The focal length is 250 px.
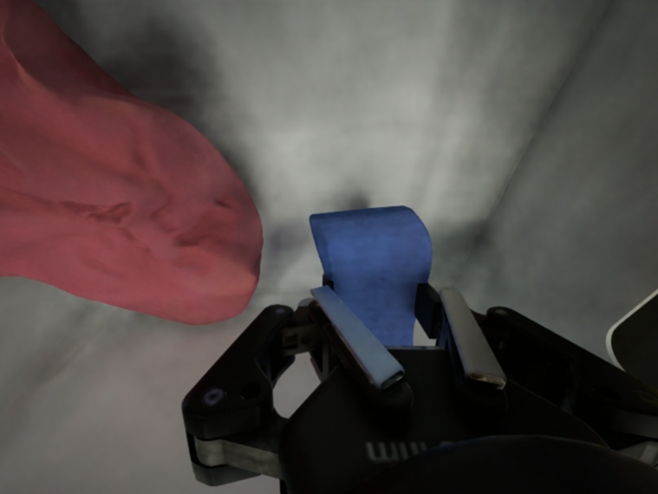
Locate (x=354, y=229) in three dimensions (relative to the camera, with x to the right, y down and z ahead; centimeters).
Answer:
(1.4, -1.0, 14.1)

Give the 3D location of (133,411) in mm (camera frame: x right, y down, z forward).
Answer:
(-136, 114, 177)

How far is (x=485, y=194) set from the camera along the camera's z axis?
0.631ft

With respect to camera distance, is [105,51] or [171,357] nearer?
[105,51]

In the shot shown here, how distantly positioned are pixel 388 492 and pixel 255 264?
0.475ft

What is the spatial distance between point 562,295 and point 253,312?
0.225 m

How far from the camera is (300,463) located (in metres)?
0.057

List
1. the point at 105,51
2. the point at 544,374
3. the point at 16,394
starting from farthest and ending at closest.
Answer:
the point at 16,394 > the point at 105,51 > the point at 544,374

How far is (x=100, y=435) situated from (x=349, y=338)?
20.0cm

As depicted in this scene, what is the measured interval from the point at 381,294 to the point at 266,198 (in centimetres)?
10.3

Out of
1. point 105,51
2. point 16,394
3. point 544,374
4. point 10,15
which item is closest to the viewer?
point 10,15

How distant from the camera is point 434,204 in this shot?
195mm

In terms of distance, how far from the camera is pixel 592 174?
0.132 m

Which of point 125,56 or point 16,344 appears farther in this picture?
point 16,344

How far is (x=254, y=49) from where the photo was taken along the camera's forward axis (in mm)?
128

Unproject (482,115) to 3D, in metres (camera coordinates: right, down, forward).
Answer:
(0.094, -0.081, 0.156)

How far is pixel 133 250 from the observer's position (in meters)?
0.142

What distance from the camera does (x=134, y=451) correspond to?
0.162 meters

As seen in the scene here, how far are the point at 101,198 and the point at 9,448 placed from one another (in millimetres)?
189

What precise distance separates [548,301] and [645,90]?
0.374 ft

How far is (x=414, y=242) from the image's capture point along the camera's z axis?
0.468ft

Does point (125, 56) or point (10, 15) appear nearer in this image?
point (10, 15)

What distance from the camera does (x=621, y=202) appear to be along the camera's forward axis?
0.120 m
